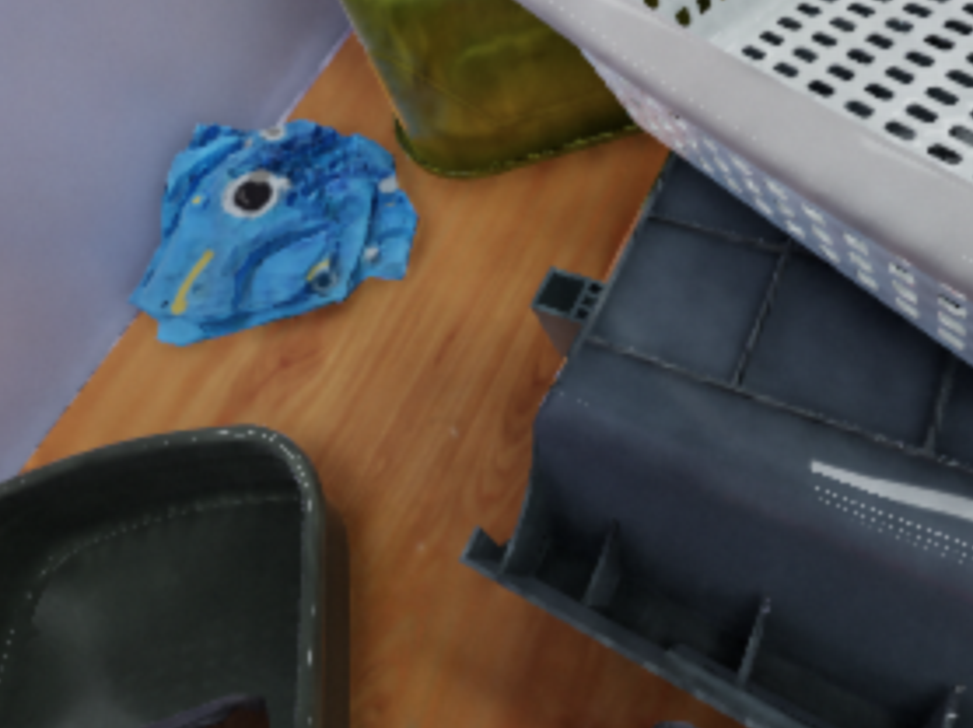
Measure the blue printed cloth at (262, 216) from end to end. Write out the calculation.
Real span: about 19.1 cm
Edges: (161, 245), (395, 180)
Apparent span = sqrt((395 - 161)^2 + (245 - 180)^2) = 243 px
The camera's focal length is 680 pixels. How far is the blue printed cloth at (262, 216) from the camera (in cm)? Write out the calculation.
Depth = focal length * real span / apparent span = 680 * 19.1 / 243 = 53.4 cm
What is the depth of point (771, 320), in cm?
20.6
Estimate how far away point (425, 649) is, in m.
0.341
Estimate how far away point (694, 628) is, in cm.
24.0
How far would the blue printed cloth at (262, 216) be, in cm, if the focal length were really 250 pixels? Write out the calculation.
Depth = focal length * real span / apparent span = 250 * 19.1 / 243 = 19.7 cm
